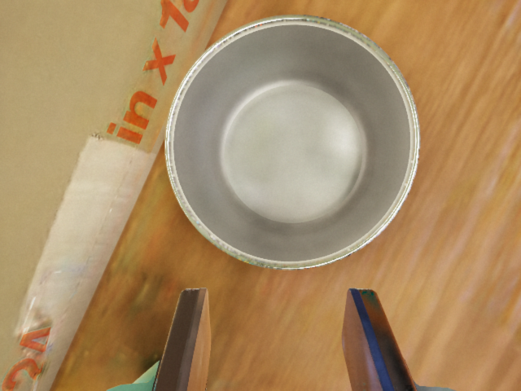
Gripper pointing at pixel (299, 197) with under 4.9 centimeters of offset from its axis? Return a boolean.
true
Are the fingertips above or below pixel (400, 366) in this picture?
above
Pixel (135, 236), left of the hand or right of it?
left
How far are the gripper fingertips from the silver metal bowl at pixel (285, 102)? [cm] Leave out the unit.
14.4
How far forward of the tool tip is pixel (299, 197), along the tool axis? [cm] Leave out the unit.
11.4
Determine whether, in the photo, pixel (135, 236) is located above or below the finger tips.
above
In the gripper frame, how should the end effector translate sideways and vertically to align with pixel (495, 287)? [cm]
12.7 right and 6.0 down
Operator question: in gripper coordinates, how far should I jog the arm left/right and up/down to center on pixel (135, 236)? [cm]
8.5 left and 5.1 down
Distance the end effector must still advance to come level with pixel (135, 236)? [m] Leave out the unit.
0.118
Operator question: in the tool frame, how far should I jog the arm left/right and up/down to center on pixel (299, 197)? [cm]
1.9 right and 2.1 down
